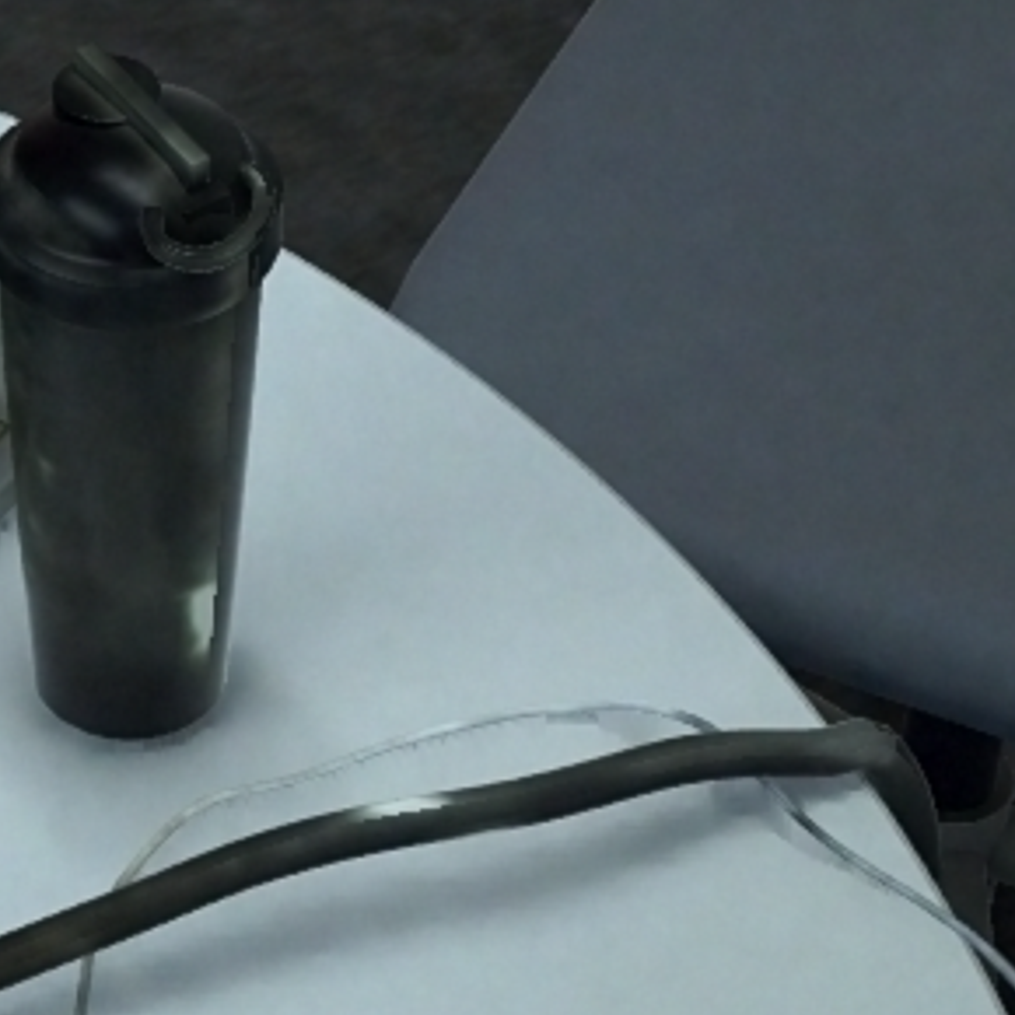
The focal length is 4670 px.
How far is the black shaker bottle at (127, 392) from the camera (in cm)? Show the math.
Actual size ≈ 7.6 cm
Opposite edges: (7, 392), (254, 392)
Size in the image = 254 - 7 = 247 px
Depth = focal length * actual size / size in the image = 4670 * 7.6 / 247 = 143.7 cm
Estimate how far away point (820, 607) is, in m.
1.896
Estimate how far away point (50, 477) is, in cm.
143.7
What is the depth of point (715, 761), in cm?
145.9
